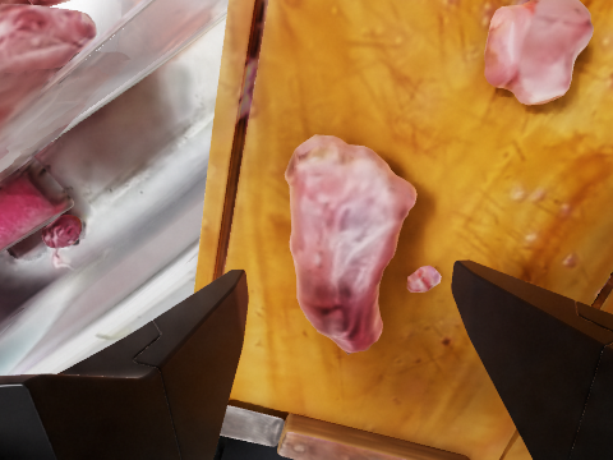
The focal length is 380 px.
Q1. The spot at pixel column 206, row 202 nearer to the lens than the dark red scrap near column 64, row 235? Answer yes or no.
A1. yes

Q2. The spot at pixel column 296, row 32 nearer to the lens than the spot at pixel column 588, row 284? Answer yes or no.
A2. yes

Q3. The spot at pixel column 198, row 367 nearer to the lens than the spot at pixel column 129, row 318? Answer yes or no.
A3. yes

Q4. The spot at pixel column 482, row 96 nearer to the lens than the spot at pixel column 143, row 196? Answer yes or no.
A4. yes

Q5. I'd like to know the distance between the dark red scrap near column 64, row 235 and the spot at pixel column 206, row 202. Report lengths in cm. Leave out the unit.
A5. 23

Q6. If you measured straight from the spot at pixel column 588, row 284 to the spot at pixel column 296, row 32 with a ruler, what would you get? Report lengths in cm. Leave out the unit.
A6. 15

